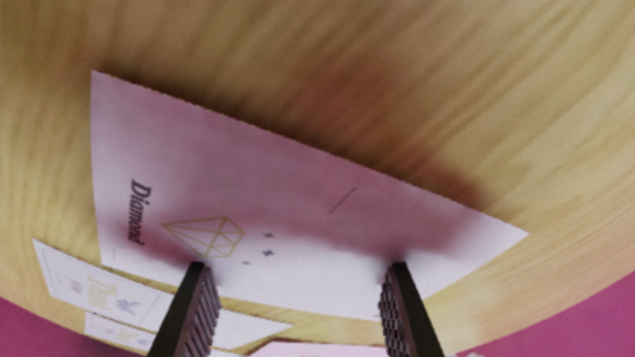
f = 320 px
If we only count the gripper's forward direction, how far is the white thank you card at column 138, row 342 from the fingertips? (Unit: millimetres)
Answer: 54 millimetres
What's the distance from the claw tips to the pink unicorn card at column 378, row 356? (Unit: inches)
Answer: 7.0 inches
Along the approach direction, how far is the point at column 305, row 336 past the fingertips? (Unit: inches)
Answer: 1.3 inches
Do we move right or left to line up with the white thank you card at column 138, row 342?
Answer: Left
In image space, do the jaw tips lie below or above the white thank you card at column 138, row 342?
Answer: Above
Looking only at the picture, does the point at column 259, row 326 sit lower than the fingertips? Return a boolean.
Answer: True
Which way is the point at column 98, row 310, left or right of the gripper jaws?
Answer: Left
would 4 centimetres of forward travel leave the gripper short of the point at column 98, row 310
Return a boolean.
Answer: False
